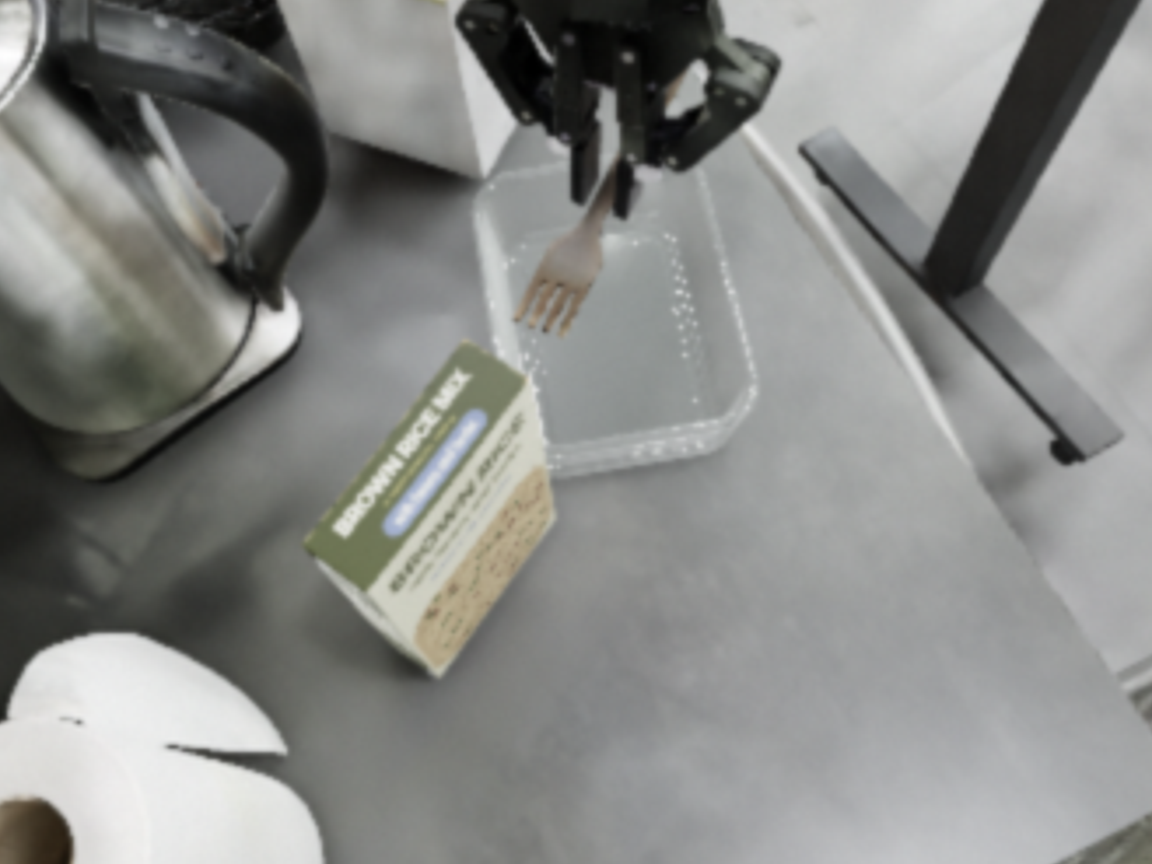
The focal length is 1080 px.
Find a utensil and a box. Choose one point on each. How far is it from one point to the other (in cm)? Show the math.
Utensil: pixel (565, 257), depth ≈ 48.7 cm
Box: pixel (428, 522), depth ≈ 40.7 cm
Difference in the image plane ≈ 12.5 cm
Depth difference = 48.7 − 40.7 = 8.0 cm
Total distance = √(difference in the image plane² + depth difference²) = √(12.5² + 8.0²) = 14.8 cm
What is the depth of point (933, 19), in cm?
177.9
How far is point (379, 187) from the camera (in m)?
0.679
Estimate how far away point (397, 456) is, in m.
0.413
